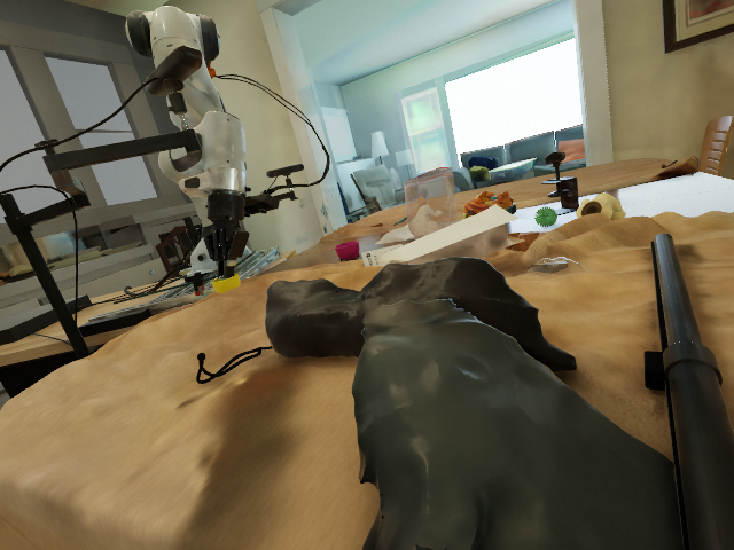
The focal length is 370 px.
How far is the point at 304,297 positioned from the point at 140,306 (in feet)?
2.672

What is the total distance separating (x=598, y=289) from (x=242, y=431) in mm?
364

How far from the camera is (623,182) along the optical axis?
0.881m

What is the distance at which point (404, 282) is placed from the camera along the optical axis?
1.170ft

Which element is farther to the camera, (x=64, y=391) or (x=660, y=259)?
(x=64, y=391)

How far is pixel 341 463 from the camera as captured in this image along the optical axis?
236 mm

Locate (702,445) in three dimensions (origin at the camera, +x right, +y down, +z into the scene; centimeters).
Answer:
(14.9, 7.6, 16.3)

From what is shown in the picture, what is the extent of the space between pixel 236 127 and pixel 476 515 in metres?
0.823

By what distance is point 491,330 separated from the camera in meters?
0.251

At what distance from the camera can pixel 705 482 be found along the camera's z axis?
14.7cm

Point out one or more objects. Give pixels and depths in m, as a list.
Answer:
- black clamp (563, 185): 0.799 m
- black rod (688, 366): 0.212 m

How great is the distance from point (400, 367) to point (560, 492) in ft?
0.323

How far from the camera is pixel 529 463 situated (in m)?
0.163

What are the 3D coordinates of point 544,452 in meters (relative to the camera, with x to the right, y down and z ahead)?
(0.081, 0.081, 0.168)

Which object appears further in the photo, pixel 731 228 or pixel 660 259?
pixel 731 228

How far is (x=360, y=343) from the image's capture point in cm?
34.8

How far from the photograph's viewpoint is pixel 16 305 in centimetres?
180.9

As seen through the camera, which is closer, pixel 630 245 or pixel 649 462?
pixel 649 462
